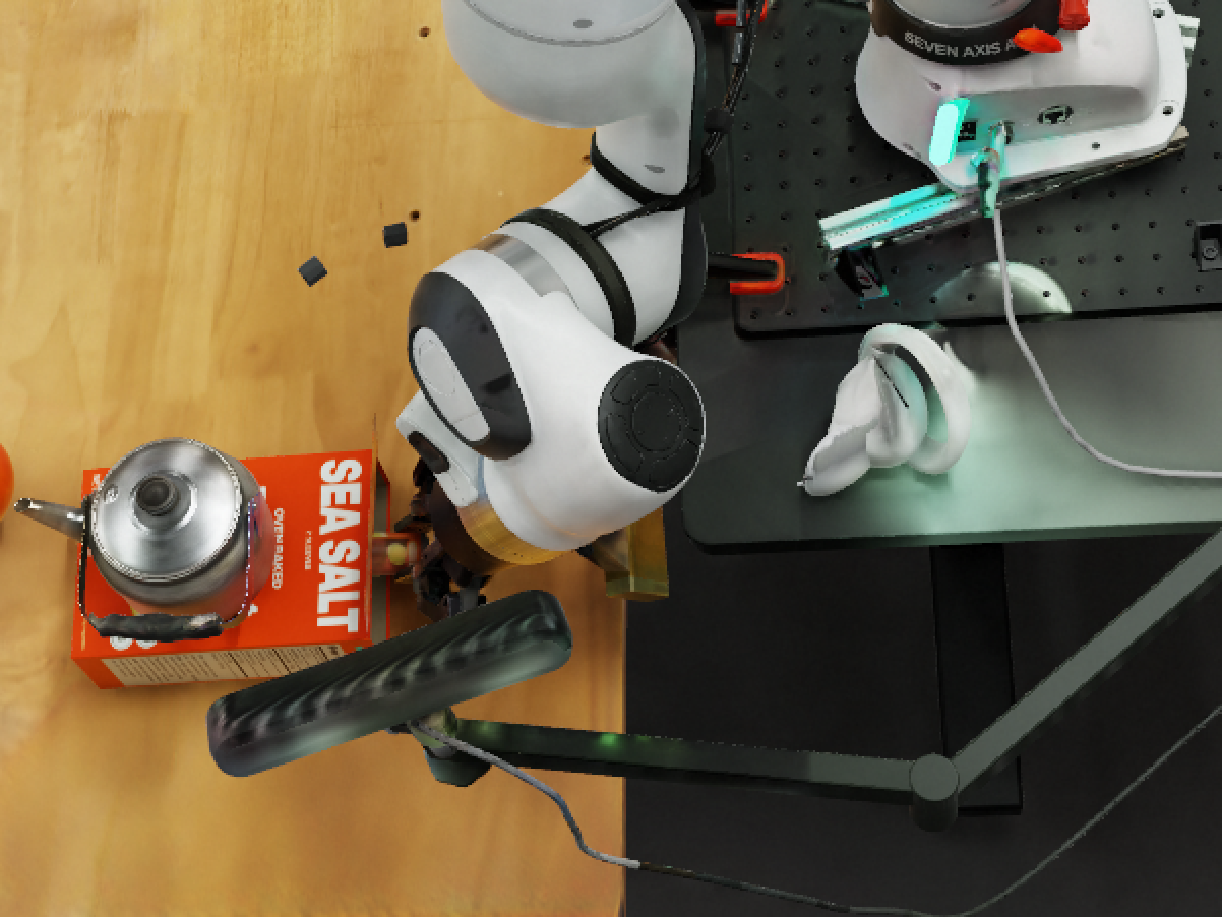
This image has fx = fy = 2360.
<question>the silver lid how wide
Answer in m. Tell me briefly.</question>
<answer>Close to 0.10 m.</answer>
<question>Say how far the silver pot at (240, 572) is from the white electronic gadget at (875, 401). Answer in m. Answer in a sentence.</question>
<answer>I get 0.42 m.</answer>
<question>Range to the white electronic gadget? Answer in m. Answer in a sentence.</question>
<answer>The camera is 1.54 m from the white electronic gadget.</answer>
